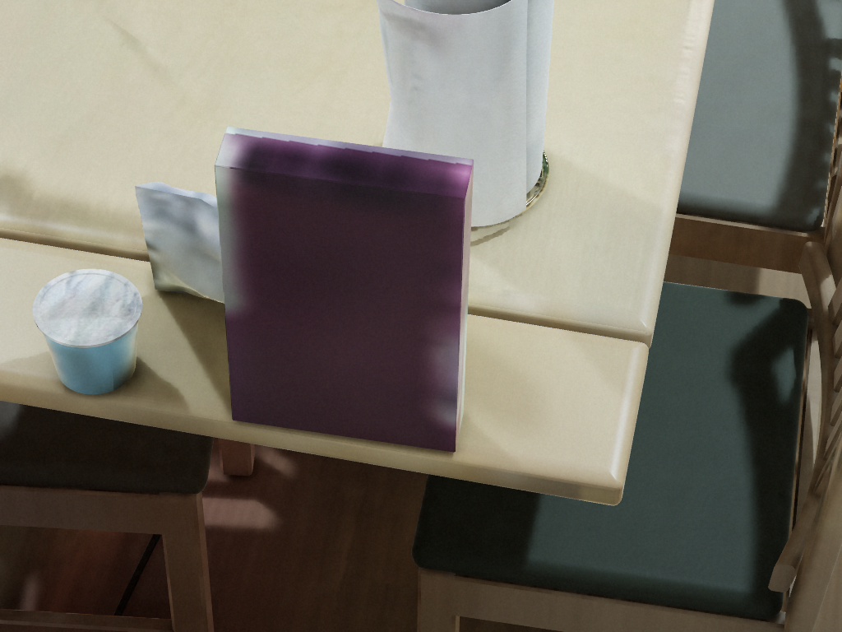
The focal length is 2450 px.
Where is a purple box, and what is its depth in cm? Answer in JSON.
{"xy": [364, 289], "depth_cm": 202.4}
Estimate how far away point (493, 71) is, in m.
2.19
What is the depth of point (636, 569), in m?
2.44
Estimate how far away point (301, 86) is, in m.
2.47
